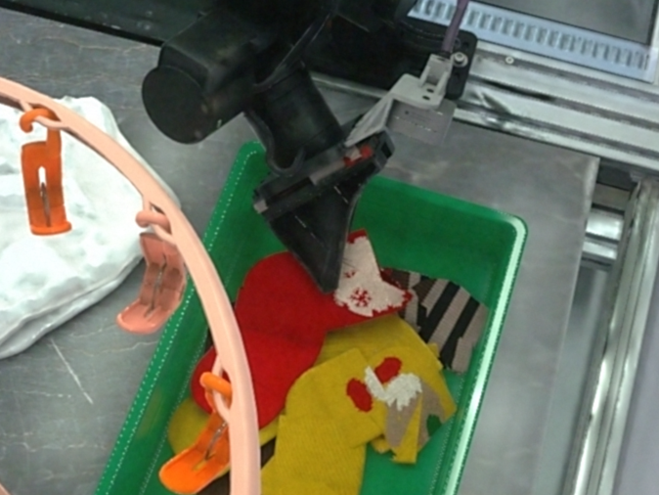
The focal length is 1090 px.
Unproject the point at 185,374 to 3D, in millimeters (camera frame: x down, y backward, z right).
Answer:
(101, -881, -115)

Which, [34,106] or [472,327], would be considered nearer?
[34,106]

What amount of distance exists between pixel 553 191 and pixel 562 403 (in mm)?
200

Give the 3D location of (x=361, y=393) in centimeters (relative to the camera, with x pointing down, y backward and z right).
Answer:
(11.4, -85.0, 2.5)

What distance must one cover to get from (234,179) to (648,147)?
0.375m

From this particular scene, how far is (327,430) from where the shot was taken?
84.0 centimetres

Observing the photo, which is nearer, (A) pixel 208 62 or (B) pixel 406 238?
(A) pixel 208 62

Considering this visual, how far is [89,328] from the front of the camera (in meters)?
0.903

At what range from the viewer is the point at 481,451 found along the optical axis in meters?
0.856

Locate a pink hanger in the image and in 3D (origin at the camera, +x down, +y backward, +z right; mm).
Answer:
(237, 403), at (49, -350, -29)

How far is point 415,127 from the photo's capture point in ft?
2.450

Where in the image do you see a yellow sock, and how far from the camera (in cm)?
(403,387), 85.6 cm

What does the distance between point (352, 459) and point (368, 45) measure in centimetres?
35.6

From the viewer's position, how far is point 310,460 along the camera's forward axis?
83.1 cm

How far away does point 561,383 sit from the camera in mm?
1006

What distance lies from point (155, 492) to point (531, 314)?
1.091ft

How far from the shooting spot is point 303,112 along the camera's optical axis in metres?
0.771

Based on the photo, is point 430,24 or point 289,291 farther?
point 430,24

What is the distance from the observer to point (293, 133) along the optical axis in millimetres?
772
